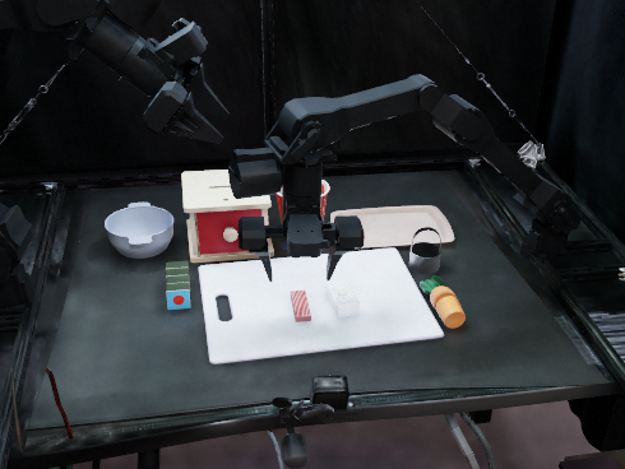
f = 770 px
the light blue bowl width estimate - 0.1 metres
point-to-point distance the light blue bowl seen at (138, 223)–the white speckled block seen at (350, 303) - 0.5 metres
